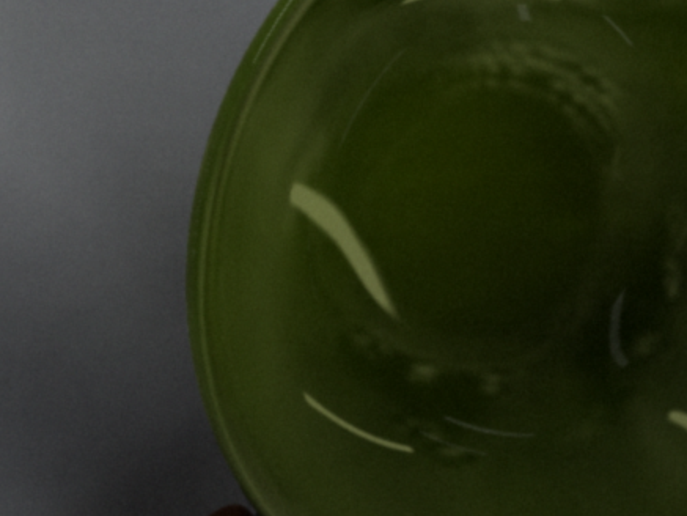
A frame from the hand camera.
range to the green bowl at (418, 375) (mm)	168
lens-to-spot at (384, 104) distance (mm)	150
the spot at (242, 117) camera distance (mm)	105
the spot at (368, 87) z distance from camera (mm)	145
